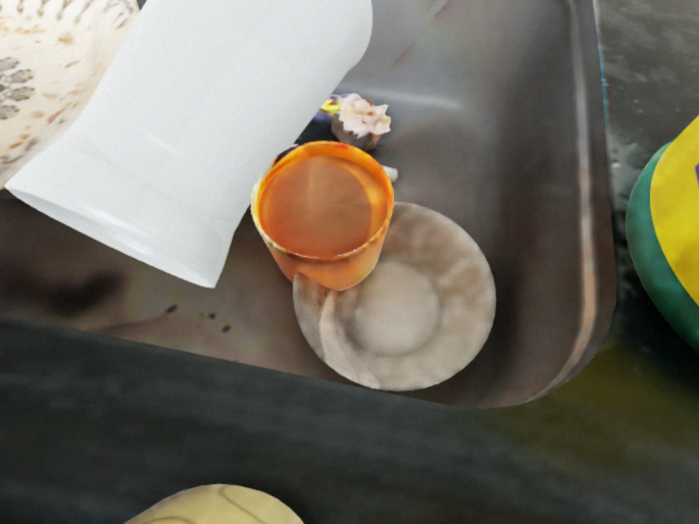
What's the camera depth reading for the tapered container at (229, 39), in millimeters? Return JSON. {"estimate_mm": 229}
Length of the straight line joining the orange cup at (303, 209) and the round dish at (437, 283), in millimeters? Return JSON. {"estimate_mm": 113}
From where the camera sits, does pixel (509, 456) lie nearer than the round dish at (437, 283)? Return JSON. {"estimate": true}
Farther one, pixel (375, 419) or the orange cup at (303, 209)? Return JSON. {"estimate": "orange cup at (303, 209)"}
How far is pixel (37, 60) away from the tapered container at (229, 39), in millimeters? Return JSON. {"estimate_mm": 188}
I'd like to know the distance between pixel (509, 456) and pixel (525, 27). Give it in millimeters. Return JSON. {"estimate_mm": 303}
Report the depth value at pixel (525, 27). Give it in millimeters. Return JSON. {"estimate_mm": 295}
